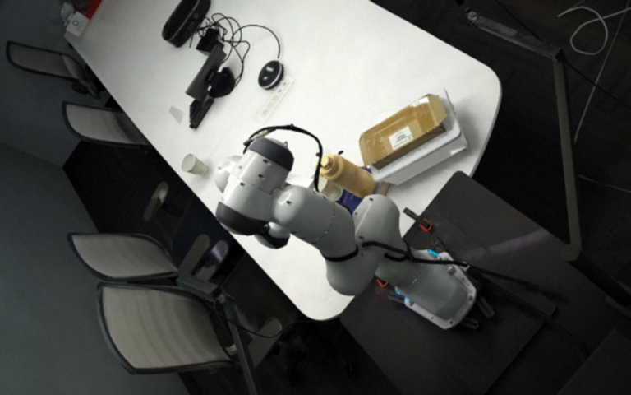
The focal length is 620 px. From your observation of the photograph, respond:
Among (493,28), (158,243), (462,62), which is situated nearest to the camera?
(493,28)

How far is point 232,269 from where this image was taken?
9.447ft

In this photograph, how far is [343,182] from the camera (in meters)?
2.051

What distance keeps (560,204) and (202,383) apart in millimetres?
2133

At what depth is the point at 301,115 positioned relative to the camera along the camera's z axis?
8.507 feet

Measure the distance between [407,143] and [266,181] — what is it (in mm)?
811

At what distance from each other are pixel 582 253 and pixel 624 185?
1.452 metres

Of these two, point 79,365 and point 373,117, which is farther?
point 79,365

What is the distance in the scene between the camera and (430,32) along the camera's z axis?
10.816 feet

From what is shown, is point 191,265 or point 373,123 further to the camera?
point 191,265

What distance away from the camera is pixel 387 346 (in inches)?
70.99

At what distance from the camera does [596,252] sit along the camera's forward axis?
2390mm

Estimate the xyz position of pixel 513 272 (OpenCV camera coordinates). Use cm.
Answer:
(52.3, 19.8, 163.8)

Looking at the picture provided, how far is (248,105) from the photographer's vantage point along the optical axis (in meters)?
2.842

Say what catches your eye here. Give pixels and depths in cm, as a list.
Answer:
- black oval speaker (191, 10): 328.9 cm
- black remote (193, 123): 302.8 cm
- black round microphone puck (268, 73): 276.9 cm
- brown cardboard box (371, 141): 206.0 cm
- chair (140, 314): 254.3 cm
- black touch panel (219, 89): 296.7 cm

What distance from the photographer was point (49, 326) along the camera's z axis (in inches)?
121.70

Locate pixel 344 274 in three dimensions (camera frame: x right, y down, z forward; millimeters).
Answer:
(67, 177, 1434)

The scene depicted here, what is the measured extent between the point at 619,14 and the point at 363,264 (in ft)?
6.401
